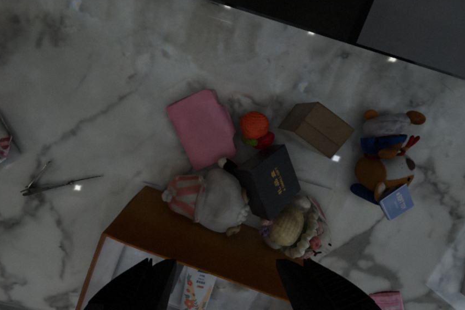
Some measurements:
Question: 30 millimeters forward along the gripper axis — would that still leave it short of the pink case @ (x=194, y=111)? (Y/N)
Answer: Y.

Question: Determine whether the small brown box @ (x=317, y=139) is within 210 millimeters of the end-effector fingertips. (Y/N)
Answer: Y.

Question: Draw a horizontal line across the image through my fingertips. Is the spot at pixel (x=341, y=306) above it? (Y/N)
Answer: N.

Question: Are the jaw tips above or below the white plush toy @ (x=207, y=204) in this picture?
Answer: Below.

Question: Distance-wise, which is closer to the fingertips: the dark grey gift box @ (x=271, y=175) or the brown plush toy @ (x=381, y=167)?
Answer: The dark grey gift box.

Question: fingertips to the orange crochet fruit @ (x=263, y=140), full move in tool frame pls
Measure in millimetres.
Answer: 55 millimeters to the right; 104 millimeters up; 73 millimeters forward.

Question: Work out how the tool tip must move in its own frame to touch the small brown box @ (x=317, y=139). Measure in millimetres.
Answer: 111 millimeters to the right; 104 millimeters up; 44 millimeters forward.

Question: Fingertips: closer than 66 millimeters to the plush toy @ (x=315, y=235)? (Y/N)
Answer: N.

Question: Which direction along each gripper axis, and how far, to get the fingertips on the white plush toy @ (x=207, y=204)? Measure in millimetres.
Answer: 19 millimeters to the left; 21 millimeters up; 60 millimeters forward.

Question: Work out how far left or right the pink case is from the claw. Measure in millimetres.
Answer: 36 millimeters to the left.

